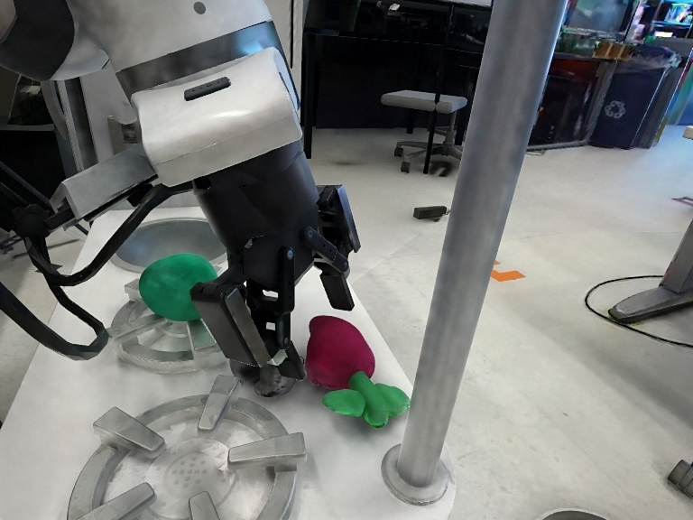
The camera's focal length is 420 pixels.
depth of the spot at column 87, row 276
Measure in inches. Answer: 8.1 inches
Is it the pink beet plush at column 340, row 348 or the power adapter at column 434, row 210 that's farther from the camera? Answer: the power adapter
how far away is the spot at column 98, row 496 from the camera in this shot
Measure in inches. Answer: 9.9 inches
Distance from the spot at column 87, row 276 to the spot at column 258, row 264? Measure in inches. Answer: 3.6 inches
Depth of the spot at column 79, row 161 from the viewer? Measure in inches. Answer: 23.1 inches
need distance the pink beet plush at column 340, row 348 to the power adapter at column 434, row 210
Measure in inches. Answer: 66.0 inches
